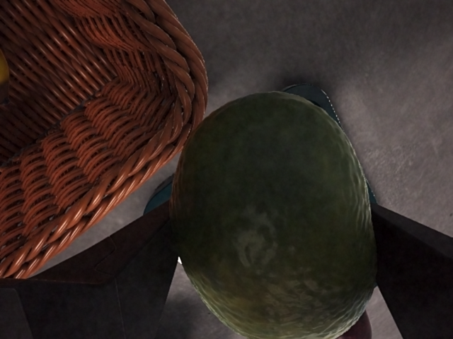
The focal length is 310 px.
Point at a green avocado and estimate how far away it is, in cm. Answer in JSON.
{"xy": [276, 206], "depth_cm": 6.5}
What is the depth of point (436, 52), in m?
0.25
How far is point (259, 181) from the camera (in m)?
0.07
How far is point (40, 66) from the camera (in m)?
0.16
